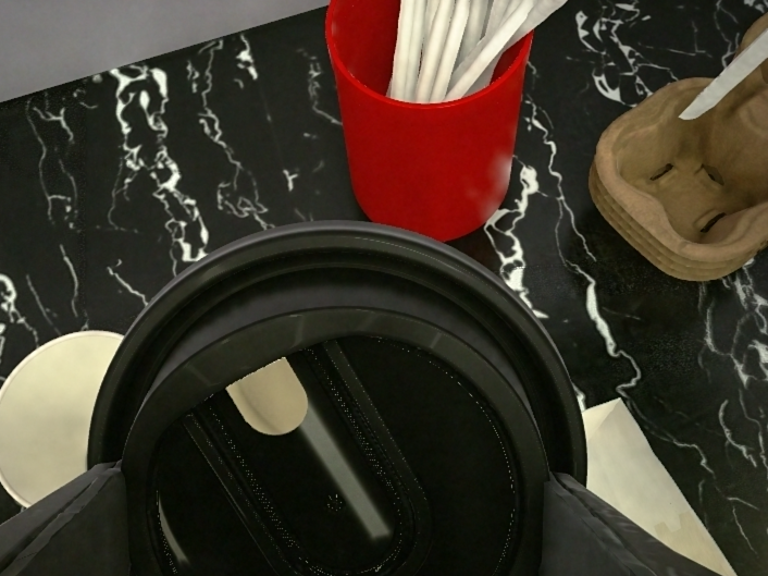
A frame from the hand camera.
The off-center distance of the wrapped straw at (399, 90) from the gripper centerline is three centimetres to the right.
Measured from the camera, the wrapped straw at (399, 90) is fifty-one centimetres away.
